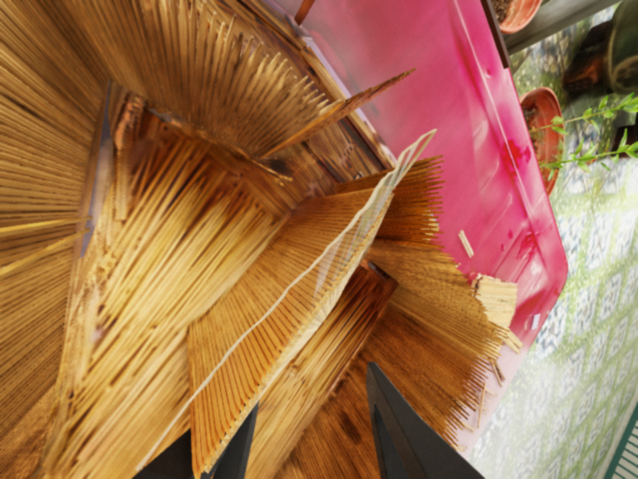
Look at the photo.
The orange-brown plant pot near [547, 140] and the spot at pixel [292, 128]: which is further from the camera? The more distant is the orange-brown plant pot near [547, 140].
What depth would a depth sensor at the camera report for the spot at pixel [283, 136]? Around 7.0 centimetres.
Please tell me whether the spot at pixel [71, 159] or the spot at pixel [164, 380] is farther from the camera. The spot at pixel [164, 380] sits farther back.
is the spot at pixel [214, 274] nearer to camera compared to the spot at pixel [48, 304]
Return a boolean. false
